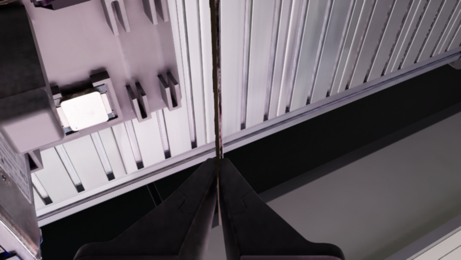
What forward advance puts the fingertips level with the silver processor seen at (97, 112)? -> ~191 mm
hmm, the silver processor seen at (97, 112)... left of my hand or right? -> left
